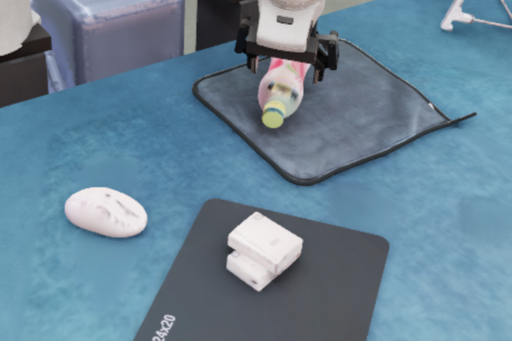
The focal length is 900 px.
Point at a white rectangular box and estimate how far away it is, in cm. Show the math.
Position in the image: (278, 254)
Edge pixels: (238, 226), (292, 258)
Size in pixels = √((292 − 238)² + (258 − 226)²) = 63 px
Actual size ≈ 7.5 cm
Distance from the camera = focal length × actual size / size in pixels = 900 × 7.5 / 63 = 107.1 cm
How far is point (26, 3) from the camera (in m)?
1.36
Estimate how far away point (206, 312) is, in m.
1.00
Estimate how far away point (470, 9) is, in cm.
167.4
